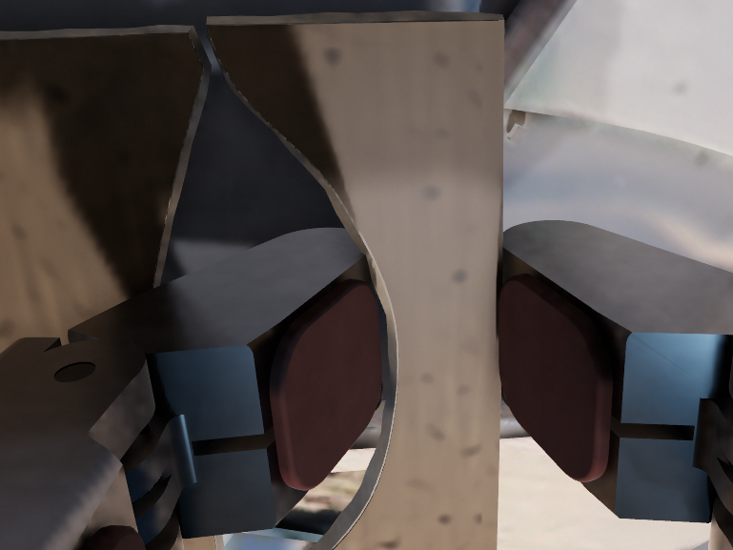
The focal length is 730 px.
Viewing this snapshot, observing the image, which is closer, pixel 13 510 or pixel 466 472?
pixel 13 510

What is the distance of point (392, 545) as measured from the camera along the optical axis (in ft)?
0.522

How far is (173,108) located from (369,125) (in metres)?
0.031

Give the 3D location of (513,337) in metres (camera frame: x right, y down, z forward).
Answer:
(0.026, 0.011, 0.130)

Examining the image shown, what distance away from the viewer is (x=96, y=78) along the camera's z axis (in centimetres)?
11.6

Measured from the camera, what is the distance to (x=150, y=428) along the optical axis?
4.22 inches

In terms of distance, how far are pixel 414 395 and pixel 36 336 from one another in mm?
68

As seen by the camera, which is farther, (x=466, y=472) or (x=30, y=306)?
(x=466, y=472)

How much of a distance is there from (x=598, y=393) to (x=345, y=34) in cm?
6.7

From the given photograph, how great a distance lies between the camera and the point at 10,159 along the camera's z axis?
0.396 ft

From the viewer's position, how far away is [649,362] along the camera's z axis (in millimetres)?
102

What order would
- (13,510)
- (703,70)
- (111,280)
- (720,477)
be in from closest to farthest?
(13,510)
(720,477)
(111,280)
(703,70)

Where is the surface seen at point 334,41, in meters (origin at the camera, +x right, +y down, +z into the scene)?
(-0.005, -0.037, 0.114)

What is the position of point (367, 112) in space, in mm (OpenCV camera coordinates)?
(0, -27, 119)

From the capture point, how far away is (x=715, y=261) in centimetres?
23.2

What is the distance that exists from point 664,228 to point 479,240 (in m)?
0.115

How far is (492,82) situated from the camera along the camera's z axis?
4.64 inches

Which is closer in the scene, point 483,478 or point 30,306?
point 30,306

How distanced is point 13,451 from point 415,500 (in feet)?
0.291

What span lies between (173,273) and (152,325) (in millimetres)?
75

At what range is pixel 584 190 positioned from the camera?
20.5 cm

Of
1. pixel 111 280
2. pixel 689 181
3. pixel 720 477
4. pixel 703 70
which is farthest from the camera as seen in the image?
pixel 689 181

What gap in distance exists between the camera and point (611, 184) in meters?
0.207
